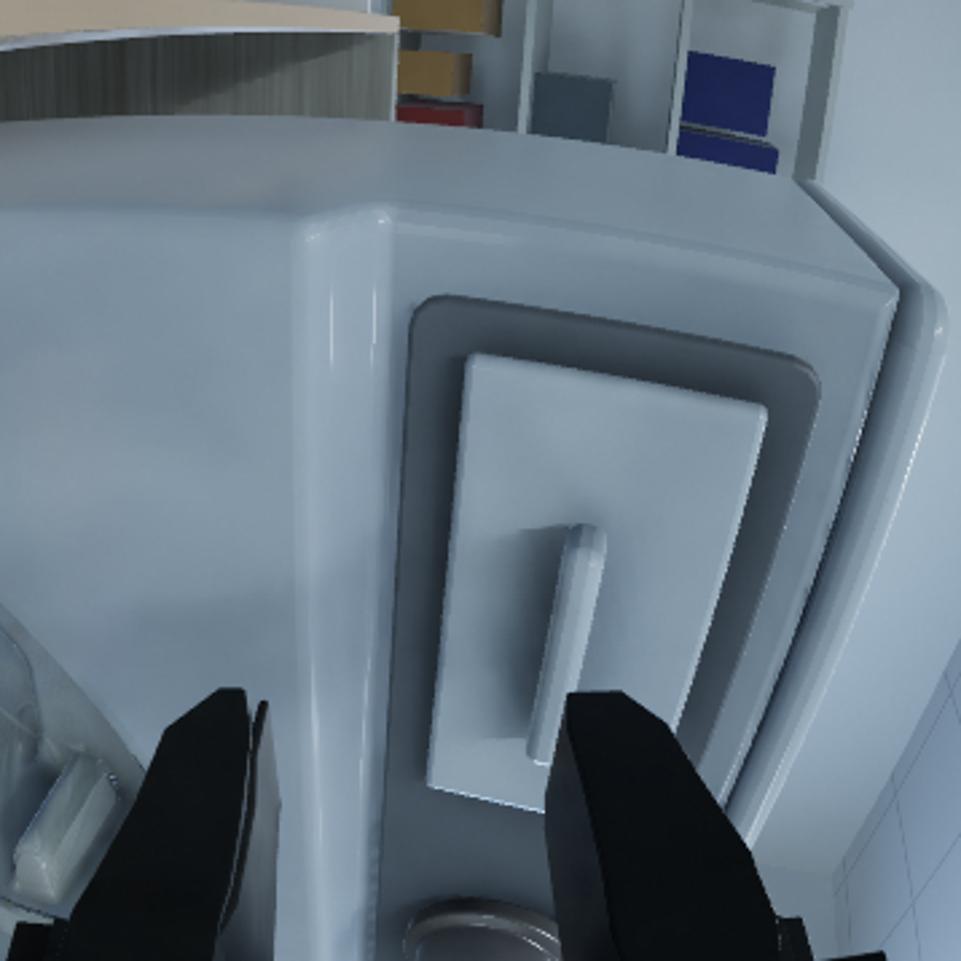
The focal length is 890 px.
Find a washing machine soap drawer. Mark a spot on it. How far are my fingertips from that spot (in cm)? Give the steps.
Where the fingertips would meet: pixel (413, 728), depth ≈ 11.1 cm
Washing machine soap drawer: pixel (543, 476), depth ≈ 14.6 cm
Forward = object depth − fingertip depth = 14.6 − 11.1 = 3.5 cm
Right of the fingertips ≈ 2.2 cm
Down from the fingertips ≈ -3.6 cm
Total distance = √(forward² + right² + down²) = √(3.5² + 2.2² + (-3.6)²) = 5.5 cm
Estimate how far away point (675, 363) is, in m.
0.133
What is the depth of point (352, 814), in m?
0.213
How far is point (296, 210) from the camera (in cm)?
12.8
